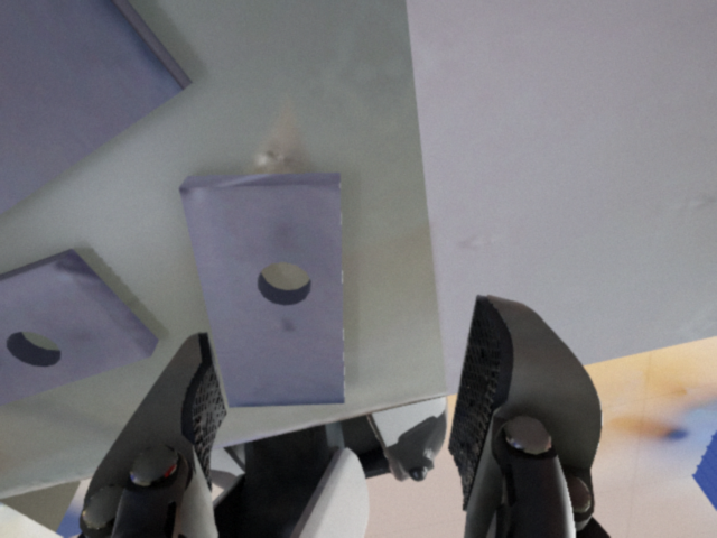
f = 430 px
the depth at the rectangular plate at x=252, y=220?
~13.5 centimetres
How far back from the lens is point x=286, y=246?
~14.1 centimetres
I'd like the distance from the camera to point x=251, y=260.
~14.4 centimetres
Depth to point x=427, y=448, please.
~91.7 centimetres
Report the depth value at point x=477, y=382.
~10.5 centimetres
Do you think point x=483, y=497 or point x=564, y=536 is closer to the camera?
point x=564, y=536
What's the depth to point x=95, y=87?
~11.1 centimetres
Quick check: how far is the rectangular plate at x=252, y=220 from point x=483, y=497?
~9.8 centimetres
